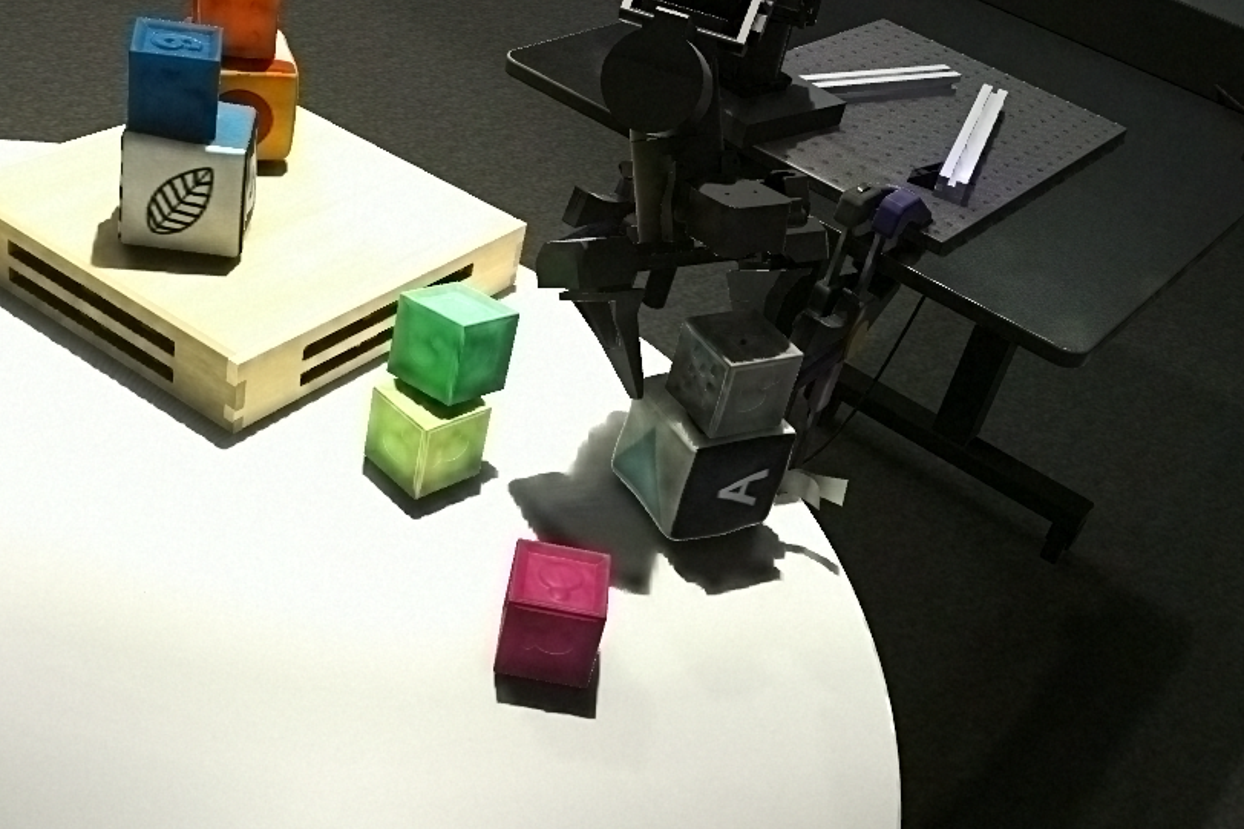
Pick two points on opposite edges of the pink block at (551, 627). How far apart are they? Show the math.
Actual size ≈ 7.4 cm
Edges: (542, 680), (566, 547)
Size in the image = √((566 − 542)² + (680 − 547)²) = 135 px
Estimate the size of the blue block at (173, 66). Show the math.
Actual size ≈ 7.5 cm
Edges: (168, 133), (178, 21)
Size in the image = √((178 − 168)² + (133 − 21)²) = 112 px
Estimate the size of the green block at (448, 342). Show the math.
Actual size ≈ 7.5 cm
Edges: (393, 331), (511, 356)
Size in the image = √((511 − 393)² + (356 − 331)²) = 121 px
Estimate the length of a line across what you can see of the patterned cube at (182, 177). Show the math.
Actual size ≈ 8.5 cm
Edges: (119, 175), (255, 180)
Size in the image = √((255 − 119)² + (180 − 175)²) = 136 px
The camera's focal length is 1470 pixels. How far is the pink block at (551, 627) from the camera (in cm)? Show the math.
Distance = focal length × actual size / size in the image = 1470 × 7.4 / 135 = 80.6 cm
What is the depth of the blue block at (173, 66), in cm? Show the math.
Distance = focal length × actual size / size in the image = 1470 × 7.5 / 112 = 98.4 cm
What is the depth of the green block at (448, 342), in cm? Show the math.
Distance = focal length × actual size / size in the image = 1470 × 7.5 / 121 = 91.1 cm
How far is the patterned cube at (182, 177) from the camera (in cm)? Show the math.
Distance = focal length × actual size / size in the image = 1470 × 8.5 / 136 = 91.9 cm
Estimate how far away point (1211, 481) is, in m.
2.536
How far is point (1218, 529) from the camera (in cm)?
242.2
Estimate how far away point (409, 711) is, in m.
0.772
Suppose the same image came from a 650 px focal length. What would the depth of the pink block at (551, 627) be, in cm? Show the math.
Distance = focal length × actual size / size in the image = 650 × 7.4 / 135 = 35.6 cm
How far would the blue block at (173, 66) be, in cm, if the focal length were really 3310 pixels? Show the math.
Distance = focal length × actual size / size in the image = 3310 × 7.5 / 112 = 221.7 cm
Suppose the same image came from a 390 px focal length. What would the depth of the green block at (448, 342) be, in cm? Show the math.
Distance = focal length × actual size / size in the image = 390 × 7.5 / 121 = 24.2 cm
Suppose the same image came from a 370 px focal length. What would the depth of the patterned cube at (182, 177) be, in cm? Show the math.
Distance = focal length × actual size / size in the image = 370 × 8.5 / 136 = 23.1 cm
